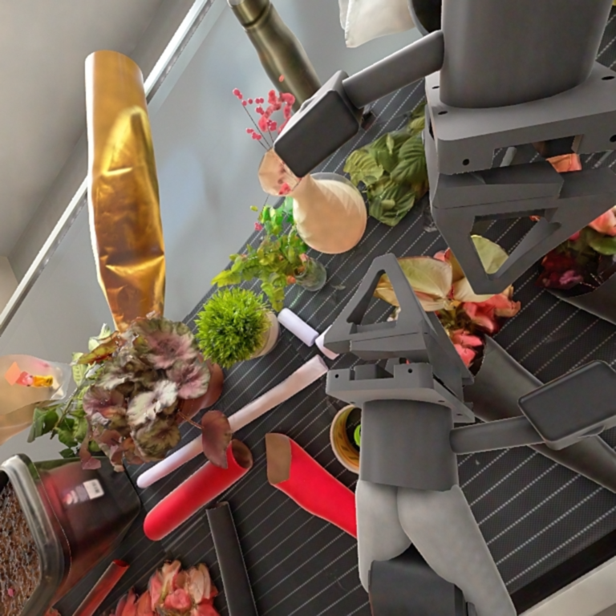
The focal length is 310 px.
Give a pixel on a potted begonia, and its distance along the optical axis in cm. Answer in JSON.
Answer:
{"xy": [151, 405], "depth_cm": 39.0}

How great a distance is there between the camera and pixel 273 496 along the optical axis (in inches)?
19.47

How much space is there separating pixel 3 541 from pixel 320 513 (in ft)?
1.737

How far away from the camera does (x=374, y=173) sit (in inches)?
17.84

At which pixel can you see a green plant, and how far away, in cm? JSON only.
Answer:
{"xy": [259, 326], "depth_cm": 44.6}

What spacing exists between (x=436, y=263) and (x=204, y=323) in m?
0.325

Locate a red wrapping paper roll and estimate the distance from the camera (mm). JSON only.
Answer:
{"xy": [108, 579], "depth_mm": 586}

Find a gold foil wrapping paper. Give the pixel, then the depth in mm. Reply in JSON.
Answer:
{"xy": [135, 180], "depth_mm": 618}

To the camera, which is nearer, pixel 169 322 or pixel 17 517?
pixel 169 322

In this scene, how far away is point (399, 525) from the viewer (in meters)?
0.171

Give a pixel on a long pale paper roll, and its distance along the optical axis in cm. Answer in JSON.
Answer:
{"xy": [259, 408], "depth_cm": 49.7}

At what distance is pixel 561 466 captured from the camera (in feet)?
1.151

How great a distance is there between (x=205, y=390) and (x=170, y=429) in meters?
0.070

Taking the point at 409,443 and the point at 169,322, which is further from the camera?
the point at 169,322

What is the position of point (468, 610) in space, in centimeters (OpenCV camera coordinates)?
(7.9, 15.0, 15.5)

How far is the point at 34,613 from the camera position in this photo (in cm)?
43.8

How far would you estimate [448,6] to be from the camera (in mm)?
119

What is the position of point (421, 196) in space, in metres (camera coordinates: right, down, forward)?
(0.156, -0.154, 0.430)

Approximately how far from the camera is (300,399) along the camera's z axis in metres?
0.492

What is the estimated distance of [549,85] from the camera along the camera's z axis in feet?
0.380

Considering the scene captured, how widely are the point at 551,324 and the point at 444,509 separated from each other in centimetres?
31.3

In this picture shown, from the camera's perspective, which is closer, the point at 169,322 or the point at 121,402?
the point at 121,402

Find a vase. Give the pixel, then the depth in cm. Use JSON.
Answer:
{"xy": [316, 205], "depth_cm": 36.2}
